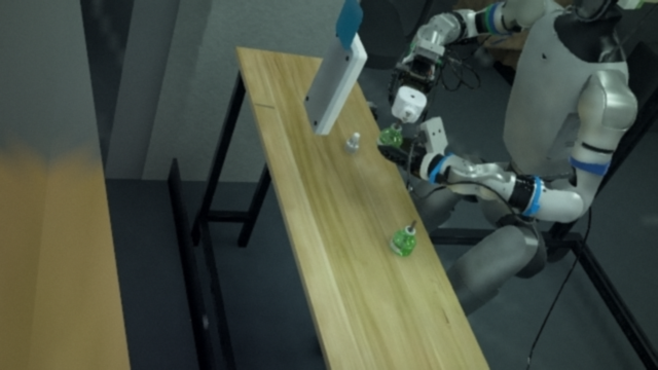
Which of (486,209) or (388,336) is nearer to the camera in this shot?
(388,336)

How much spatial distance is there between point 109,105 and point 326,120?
1449mm

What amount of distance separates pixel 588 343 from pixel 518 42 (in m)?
1.412

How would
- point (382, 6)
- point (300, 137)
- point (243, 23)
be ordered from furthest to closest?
point (382, 6) → point (243, 23) → point (300, 137)

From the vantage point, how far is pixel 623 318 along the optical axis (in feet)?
7.563

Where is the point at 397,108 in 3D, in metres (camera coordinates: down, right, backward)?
(-0.140, 0.125, -1.319)

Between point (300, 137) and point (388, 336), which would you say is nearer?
point (388, 336)

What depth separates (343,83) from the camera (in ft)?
3.831

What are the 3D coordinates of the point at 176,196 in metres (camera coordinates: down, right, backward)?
(0.035, -0.455, -2.151)

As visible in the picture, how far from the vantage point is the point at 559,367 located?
224.2 centimetres

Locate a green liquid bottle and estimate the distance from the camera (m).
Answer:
(387,139), 1.377 m

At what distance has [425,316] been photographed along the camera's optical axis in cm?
127.5

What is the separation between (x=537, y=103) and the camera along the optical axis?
1.339 meters

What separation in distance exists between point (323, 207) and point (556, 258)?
4.792 feet

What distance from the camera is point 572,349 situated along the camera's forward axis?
2.316m

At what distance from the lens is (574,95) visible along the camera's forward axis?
1264mm

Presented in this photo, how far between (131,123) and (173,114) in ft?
0.401

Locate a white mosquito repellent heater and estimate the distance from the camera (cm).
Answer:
[406,109], 129.6 cm

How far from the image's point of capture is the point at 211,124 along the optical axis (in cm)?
217.4
